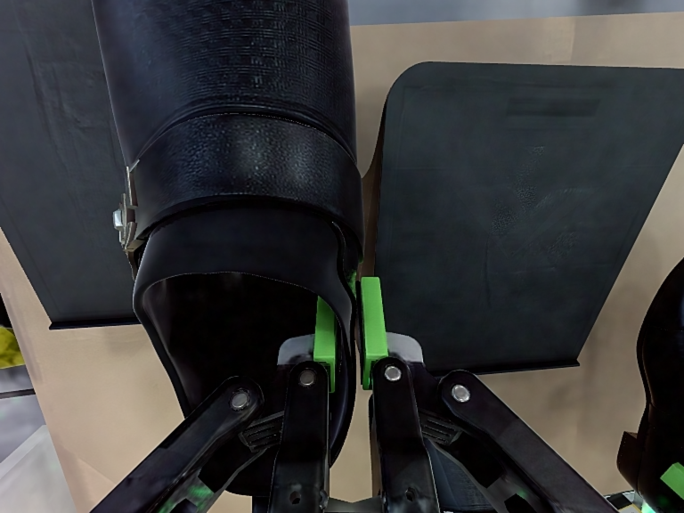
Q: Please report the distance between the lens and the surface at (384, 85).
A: About 11.6 in
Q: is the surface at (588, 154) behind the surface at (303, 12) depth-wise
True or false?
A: True
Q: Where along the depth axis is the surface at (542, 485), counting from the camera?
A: About 2.8 in
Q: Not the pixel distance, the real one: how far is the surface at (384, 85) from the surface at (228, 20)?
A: About 9.5 in
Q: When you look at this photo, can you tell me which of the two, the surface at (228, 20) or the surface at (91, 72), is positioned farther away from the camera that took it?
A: The surface at (91, 72)
